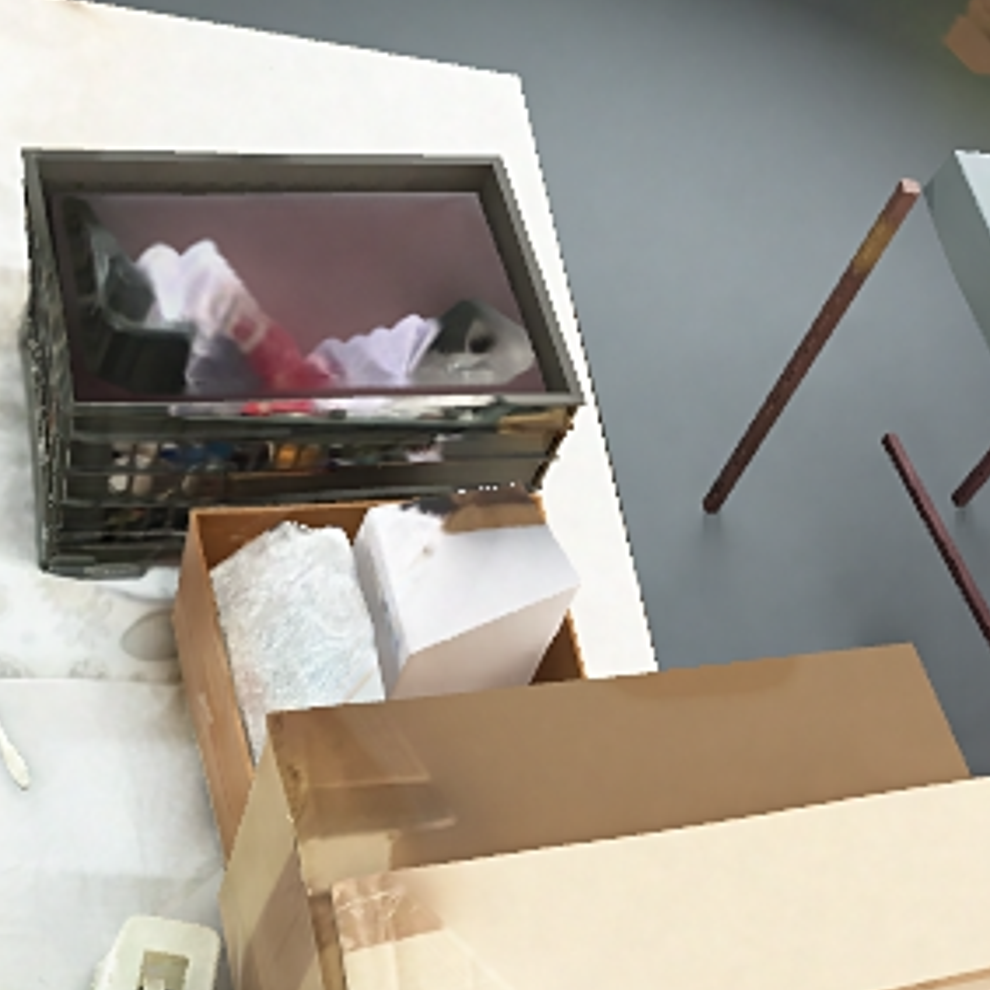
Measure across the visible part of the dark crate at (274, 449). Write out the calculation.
Real size ≈ 44.5 cm
Opposite edges: (31, 361), (562, 337)
Apparent size = sqrt((562 - 31)^2 + (361 - 337)^2) = 532 px
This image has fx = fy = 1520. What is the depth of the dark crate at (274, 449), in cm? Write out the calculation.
Distance = focal length * real size / apparent size = 1520 * 44.5 / 532 = 127.1 cm
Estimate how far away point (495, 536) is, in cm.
117.6
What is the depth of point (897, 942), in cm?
95.9
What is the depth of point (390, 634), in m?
1.135
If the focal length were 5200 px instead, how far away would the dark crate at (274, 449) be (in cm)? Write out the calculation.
Distance = focal length * real size / apparent size = 5200 * 44.5 / 532 = 435.0 cm
